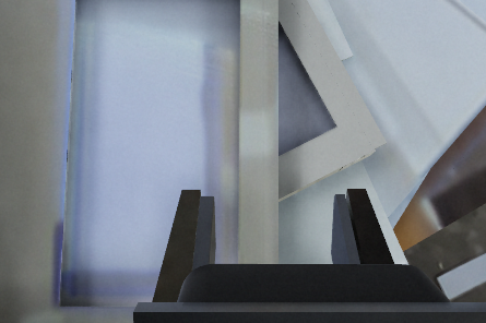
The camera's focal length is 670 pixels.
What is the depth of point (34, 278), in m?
0.20
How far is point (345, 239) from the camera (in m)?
0.13
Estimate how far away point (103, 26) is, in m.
0.23
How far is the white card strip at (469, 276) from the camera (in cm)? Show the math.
Physical size ≈ 4.3 cm
Edges: (463, 264), (474, 286)
Apparent size = √((474 − 463)² + (286 − 264)²) = 25 px
Depth = focal length × physical size ÷ apparent size = 670 × 4.3 ÷ 25 = 115.2 cm
